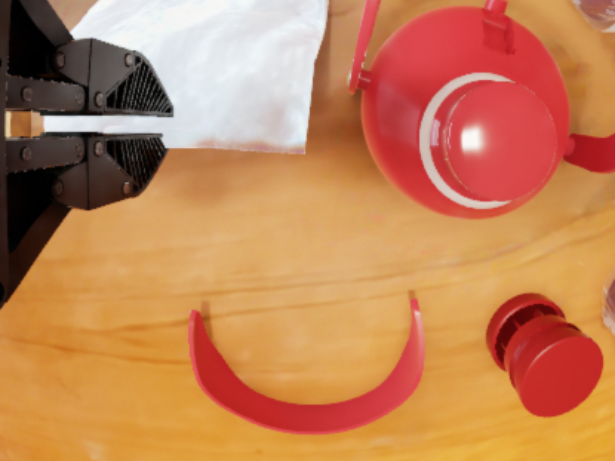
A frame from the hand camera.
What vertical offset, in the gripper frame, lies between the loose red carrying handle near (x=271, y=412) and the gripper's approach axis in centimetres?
It's 20.0 cm down.
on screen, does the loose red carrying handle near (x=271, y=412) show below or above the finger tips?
In the picture, the loose red carrying handle near (x=271, y=412) is below the finger tips.
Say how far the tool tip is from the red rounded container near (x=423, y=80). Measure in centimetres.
Something like 13.5 cm.
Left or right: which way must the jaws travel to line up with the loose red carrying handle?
It's right for the loose red carrying handle.
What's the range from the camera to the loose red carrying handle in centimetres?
That's 27.7 cm.
